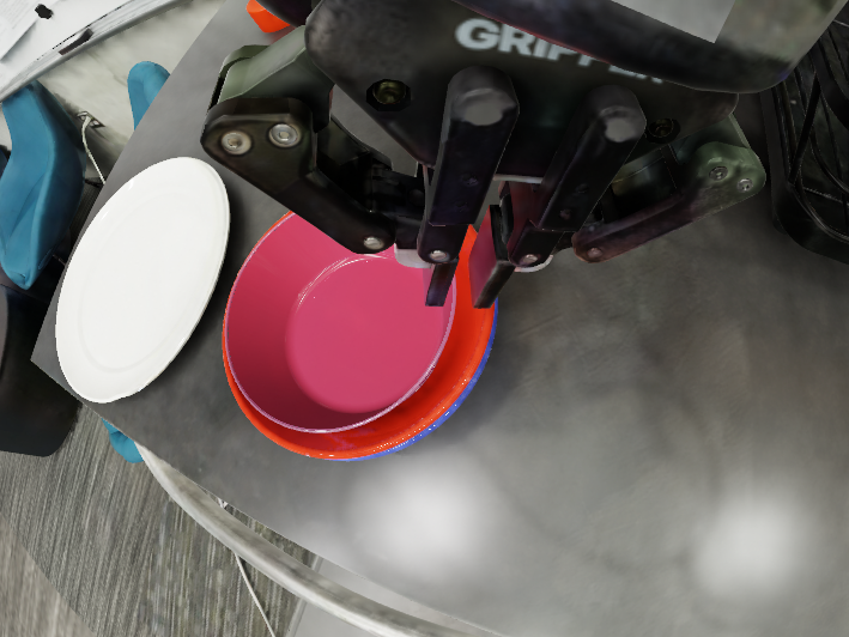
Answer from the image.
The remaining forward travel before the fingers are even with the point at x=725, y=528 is 1.1 inches.
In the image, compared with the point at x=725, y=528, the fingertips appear higher.
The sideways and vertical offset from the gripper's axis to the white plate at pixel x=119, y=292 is 10.0 inches left and 3.2 inches up.
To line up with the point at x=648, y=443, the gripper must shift right.
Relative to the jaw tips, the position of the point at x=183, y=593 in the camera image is lower.
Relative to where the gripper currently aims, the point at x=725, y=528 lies 5.4 inches right and 4.2 inches down.
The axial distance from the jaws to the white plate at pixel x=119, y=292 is 6.9 inches.
